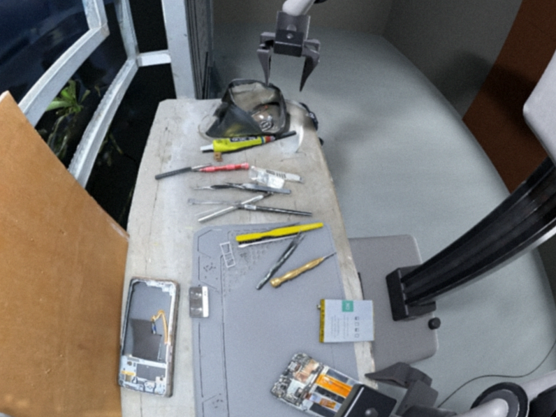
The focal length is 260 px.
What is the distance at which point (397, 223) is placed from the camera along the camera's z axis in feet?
3.776

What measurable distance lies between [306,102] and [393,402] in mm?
1633

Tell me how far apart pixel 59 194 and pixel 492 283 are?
1.677 metres

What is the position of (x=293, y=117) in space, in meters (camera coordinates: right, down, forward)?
(0.038, -0.216, 0.589)

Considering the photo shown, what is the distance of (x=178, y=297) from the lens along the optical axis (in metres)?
0.350

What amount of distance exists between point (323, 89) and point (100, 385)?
6.208ft

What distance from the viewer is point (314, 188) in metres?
0.485

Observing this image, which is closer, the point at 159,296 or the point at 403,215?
the point at 159,296

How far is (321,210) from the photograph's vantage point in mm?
461

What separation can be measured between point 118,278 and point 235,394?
242 millimetres

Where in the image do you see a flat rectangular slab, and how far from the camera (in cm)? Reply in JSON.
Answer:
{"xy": [339, 311], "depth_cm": 36.0}

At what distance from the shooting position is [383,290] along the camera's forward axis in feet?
2.519

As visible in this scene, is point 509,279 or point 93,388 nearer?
point 93,388

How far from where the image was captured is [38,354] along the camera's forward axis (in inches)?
5.49

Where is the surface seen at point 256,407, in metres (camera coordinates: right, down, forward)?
(-0.021, 0.274, 0.281)

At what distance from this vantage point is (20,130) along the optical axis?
14.8cm

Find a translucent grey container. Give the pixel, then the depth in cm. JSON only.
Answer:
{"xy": [244, 91], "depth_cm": 54.3}

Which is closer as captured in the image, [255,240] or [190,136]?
[255,240]

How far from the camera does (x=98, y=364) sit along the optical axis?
0.230m
